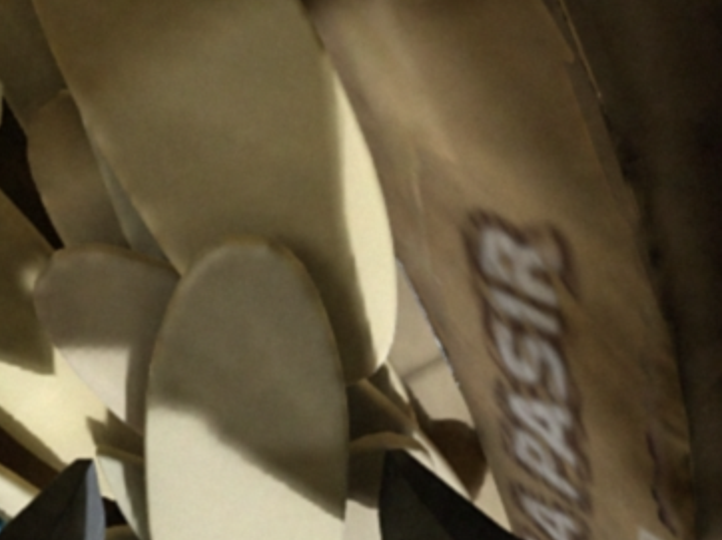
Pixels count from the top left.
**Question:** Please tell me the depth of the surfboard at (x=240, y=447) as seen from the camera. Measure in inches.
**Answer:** 4.2 in

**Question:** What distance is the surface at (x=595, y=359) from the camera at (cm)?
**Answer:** 9.9 cm

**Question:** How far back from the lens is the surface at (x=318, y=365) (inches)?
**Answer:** 4.0 in

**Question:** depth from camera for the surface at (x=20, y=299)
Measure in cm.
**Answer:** 11.5 cm

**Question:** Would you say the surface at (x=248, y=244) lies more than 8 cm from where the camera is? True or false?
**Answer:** true

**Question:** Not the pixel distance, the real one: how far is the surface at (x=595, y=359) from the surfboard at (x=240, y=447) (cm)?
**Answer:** 5.3 cm

